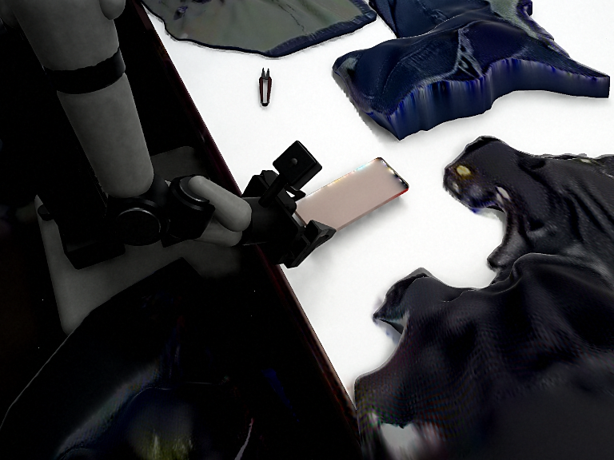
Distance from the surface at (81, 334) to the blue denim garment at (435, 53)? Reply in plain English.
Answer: 37.5 inches
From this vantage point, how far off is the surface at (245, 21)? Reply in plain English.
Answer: Maybe 39.2 inches.
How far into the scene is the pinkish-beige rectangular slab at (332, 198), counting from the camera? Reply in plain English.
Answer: Approximately 30.1 inches.
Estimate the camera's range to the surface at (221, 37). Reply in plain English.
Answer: It's about 38.7 inches away.
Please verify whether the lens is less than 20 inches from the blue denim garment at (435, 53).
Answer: no
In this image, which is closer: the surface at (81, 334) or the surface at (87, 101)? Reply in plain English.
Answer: I'd say the surface at (87, 101).
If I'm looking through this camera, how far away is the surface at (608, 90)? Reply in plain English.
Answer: Its depth is about 35.9 inches.
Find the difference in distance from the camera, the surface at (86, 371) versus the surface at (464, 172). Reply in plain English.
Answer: My estimate is 12.9 inches.
